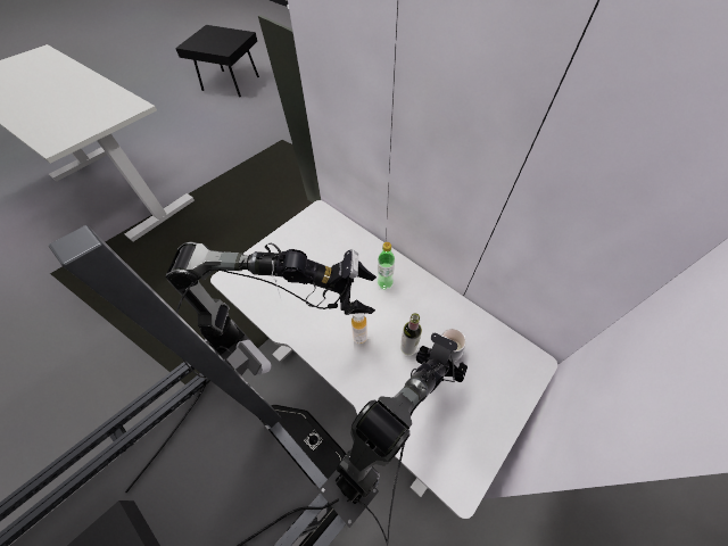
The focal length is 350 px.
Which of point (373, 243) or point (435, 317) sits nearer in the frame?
point (435, 317)

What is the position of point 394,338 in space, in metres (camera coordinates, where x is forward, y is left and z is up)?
(1.238, -0.108, -0.233)

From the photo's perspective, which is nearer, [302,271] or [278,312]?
[302,271]

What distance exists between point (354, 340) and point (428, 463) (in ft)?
1.458

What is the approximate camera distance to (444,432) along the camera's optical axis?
41.69 inches

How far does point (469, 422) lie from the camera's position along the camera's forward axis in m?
1.073

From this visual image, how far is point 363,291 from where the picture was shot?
135.0 centimetres

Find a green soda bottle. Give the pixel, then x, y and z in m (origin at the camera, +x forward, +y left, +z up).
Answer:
(382, 279), at (1.286, -0.070, -0.023)

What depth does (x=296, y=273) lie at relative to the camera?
0.830 metres

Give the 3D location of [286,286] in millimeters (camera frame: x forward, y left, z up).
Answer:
(1372, 301, -51)

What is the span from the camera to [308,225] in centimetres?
154.6

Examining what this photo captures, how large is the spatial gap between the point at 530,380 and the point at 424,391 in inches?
22.24

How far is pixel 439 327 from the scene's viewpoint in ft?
4.128

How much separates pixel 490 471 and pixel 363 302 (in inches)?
26.89

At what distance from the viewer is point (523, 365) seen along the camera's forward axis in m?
1.168

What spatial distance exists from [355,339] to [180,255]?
0.599 metres

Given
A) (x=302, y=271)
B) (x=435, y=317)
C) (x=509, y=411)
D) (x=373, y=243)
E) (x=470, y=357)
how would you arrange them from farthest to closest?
(x=373, y=243), (x=435, y=317), (x=470, y=357), (x=509, y=411), (x=302, y=271)

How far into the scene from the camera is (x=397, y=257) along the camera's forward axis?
1.439 metres

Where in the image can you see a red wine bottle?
(414, 338)
